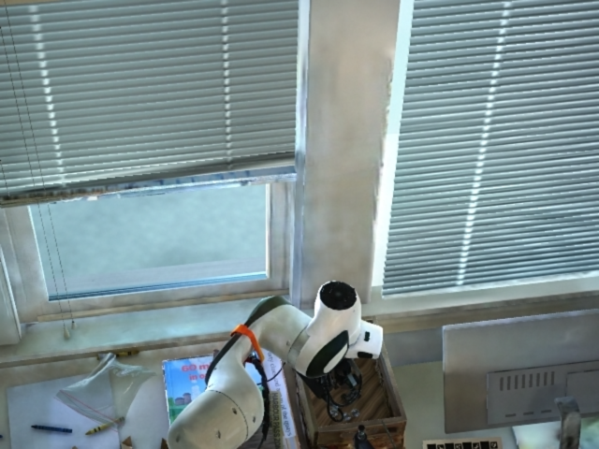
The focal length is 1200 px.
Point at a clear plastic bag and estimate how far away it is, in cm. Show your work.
Pixel: (95, 403)
Opposite edges: (86, 416), (121, 363)
Apparent span = sqrt((121 - 86)^2 + (416 - 363)^2) = 64 px
True span: about 13.1 cm
Depth = focal length * true span / apparent span = 1200 * 13.1 / 64 = 245.6 cm
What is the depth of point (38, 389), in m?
2.549
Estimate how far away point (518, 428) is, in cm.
273.2
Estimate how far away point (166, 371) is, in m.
2.509
